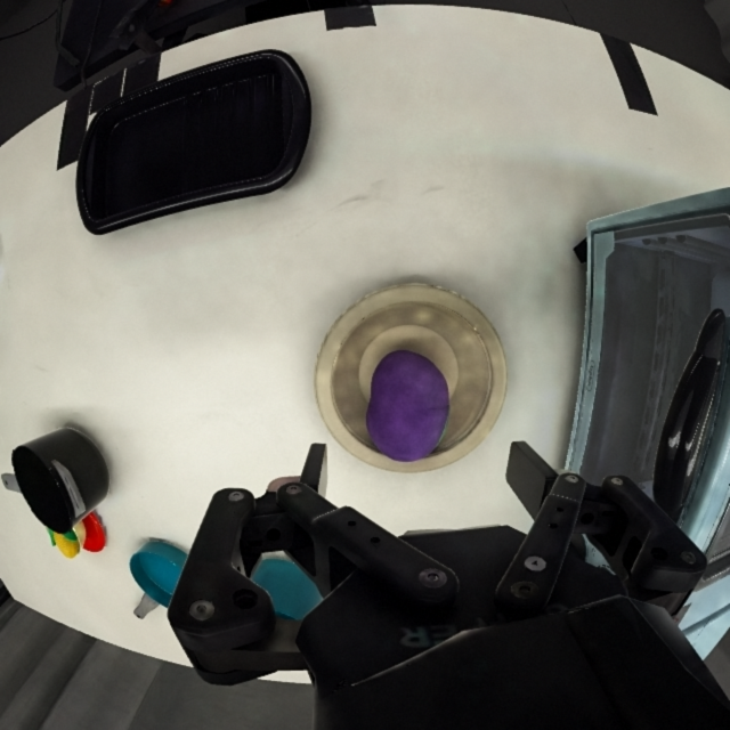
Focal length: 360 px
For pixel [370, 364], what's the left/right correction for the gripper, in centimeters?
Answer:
left: 1.7 cm
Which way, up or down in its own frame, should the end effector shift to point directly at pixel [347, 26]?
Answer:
up
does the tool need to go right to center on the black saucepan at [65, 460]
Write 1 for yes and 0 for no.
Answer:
0
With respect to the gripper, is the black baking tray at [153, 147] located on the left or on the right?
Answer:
left
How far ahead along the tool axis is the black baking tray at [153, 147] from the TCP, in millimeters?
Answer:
166 mm
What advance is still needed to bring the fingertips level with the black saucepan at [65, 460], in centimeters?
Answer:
10.7 cm
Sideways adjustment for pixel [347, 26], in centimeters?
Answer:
left: 3.9 cm
